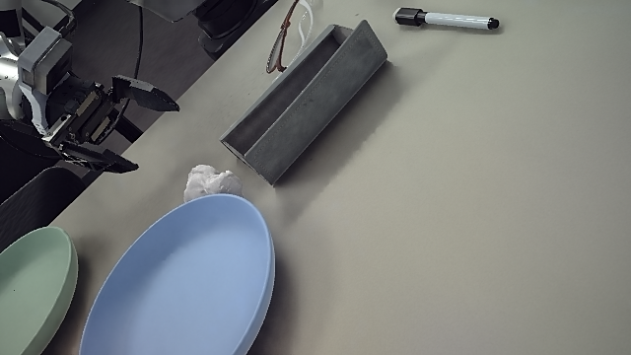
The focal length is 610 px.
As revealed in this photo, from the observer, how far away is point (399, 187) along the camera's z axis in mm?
448

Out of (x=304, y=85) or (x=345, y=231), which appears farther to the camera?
(x=304, y=85)

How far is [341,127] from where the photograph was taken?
0.528 m

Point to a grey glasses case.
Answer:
(312, 102)

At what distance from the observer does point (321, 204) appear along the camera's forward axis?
48.4 cm

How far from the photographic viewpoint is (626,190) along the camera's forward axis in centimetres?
34.8

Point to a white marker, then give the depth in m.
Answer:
(408, 16), 0.546 m

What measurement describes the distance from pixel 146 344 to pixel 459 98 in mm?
318

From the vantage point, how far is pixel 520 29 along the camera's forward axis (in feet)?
1.557

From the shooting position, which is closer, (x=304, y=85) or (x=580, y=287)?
(x=580, y=287)

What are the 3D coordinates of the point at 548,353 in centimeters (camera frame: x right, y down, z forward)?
(12.2, 9.2, 31.9)

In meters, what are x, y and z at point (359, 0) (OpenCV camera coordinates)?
(0.046, -0.184, 0.635)

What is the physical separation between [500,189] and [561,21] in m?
0.151

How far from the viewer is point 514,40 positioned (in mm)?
471

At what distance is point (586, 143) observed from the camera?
381 mm

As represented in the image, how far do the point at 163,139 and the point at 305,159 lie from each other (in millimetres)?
238

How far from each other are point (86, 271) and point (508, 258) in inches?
17.25

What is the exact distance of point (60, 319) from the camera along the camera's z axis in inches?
22.48

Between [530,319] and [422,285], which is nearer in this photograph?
[530,319]
